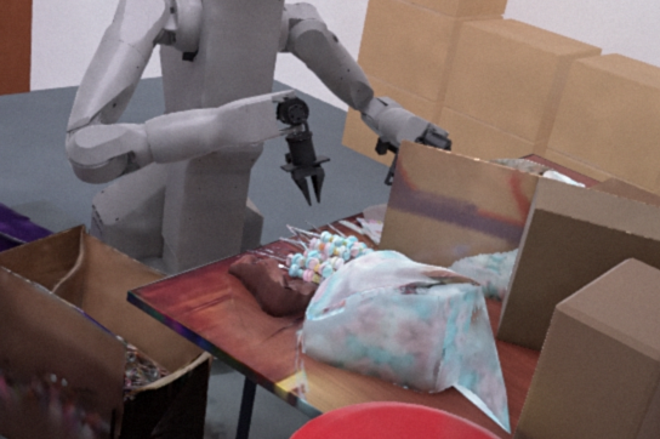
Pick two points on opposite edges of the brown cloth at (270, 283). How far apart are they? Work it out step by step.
Real span ≈ 8.4 cm
Opposite edges: (258, 304), (280, 267)
Span in the image = sqrt((280 - 258)^2 + (304 - 267)^2) = 43 px
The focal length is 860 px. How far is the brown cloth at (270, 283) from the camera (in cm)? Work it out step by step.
Distance = focal length * real span / span in the image = 860 * 8.4 / 43 = 168.0 cm
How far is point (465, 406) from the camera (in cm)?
151.3
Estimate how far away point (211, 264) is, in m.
1.787
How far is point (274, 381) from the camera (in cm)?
146.9
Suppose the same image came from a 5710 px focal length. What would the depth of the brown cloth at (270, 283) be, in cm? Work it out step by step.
Distance = focal length * real span / span in the image = 5710 * 8.4 / 43 = 1115.4 cm
